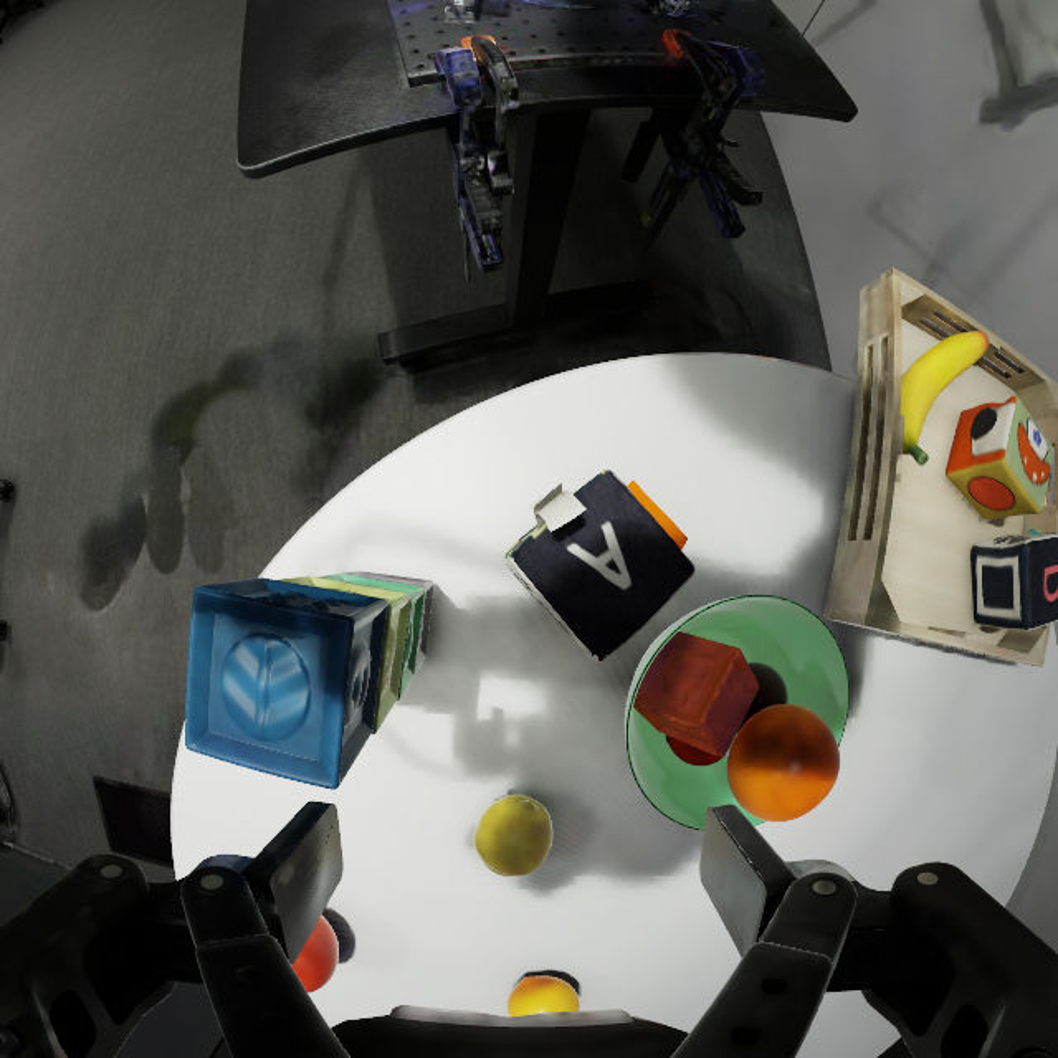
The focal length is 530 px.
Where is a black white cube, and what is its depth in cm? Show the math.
Position in the image: (579, 554)
Opposite edges: (543, 606), (654, 502)
Apparent size = sqrt((654 - 543)^2 + (606 - 502)^2) = 152 px
True size: about 8.4 cm
Distance from the camera = focal length * true size / apparent size = 530 * 8.4 / 152 = 29.3 cm
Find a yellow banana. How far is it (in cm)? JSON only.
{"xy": [924, 372], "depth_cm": 35.3}
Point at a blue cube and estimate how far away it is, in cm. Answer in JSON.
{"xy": [290, 655], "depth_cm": 14.2}
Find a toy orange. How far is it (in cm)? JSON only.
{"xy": [779, 776], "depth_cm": 24.8}
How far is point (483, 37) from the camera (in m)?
0.29
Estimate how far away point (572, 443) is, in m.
0.37
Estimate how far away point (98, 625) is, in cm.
101.8
